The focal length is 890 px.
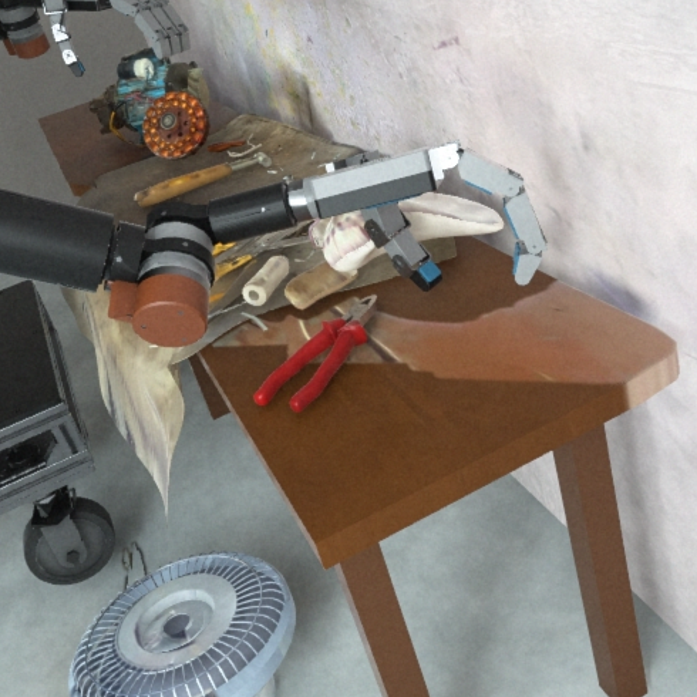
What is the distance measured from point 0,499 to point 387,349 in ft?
2.294

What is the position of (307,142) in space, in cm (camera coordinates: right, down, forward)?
(-6.9, -35.1, 150.3)

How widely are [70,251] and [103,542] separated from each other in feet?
2.617

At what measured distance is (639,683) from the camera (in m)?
1.062

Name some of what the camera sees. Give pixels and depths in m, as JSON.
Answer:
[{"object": "red handled pliers", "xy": [333, 330], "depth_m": 0.920}, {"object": "copper wound motor stator", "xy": [165, 141], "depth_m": 1.650}, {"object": "hammer", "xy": [175, 185], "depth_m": 1.464}, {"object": "small off-white spool", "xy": [268, 275], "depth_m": 1.054}]

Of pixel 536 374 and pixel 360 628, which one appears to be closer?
pixel 536 374

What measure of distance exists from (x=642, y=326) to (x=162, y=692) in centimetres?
66.8

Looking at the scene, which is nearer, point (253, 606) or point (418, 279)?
point (418, 279)

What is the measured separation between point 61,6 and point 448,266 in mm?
981

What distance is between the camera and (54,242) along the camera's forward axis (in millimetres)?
793

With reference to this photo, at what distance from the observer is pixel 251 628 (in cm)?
109.1

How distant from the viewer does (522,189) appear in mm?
820

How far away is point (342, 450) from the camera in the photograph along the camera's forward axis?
78.2cm

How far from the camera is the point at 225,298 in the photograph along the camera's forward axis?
1077 millimetres

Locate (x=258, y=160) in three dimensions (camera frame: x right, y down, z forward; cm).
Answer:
(-15.4, -32.1, 150.5)

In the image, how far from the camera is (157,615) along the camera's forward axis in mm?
1182

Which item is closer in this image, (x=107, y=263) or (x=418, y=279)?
(x=107, y=263)

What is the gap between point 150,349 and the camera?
1136mm
